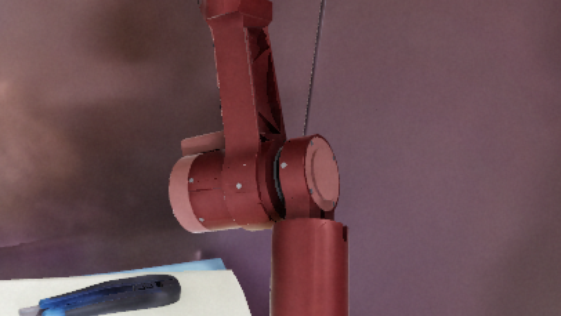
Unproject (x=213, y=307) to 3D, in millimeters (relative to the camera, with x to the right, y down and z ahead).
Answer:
(-70, 156, 755)

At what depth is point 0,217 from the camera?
32.53 inches

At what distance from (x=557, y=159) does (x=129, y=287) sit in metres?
0.871

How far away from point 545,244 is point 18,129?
1.018 meters

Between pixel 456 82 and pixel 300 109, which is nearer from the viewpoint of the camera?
pixel 300 109

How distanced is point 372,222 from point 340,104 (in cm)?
22.7

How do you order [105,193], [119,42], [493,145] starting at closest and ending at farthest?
[119,42] → [105,193] → [493,145]

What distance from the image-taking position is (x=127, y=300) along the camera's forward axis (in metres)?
0.721

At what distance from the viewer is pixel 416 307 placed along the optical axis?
1.290m

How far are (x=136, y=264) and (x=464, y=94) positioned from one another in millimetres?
557

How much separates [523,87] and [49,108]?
754 mm

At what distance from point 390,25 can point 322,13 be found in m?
0.113

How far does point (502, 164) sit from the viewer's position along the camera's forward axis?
124.6 centimetres

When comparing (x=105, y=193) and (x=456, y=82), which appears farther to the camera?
(x=456, y=82)

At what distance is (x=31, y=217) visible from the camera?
84.6 cm

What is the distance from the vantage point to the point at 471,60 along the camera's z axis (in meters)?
1.108

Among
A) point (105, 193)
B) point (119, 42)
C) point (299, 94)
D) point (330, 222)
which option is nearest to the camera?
point (330, 222)

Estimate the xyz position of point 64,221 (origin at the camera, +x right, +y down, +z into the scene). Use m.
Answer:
(-0.264, 0.077, 0.871)

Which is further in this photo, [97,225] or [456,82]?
[456,82]

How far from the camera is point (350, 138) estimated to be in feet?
3.447

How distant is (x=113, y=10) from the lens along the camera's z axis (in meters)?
0.797

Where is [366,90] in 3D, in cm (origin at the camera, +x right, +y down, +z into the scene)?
(12.0, -9.4, 102.9)

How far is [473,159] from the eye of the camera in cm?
120.3
